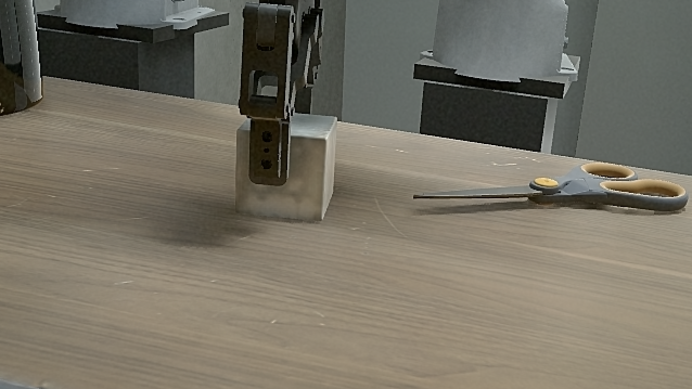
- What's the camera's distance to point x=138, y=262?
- 18.1 inches
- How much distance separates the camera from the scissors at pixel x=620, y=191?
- 23.7 inches
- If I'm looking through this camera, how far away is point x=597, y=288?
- 18.0 inches
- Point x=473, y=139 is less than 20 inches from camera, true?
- No
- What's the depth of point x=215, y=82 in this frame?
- 98.4 inches
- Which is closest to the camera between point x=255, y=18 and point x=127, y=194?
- Point x=255, y=18
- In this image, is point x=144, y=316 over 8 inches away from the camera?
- Yes
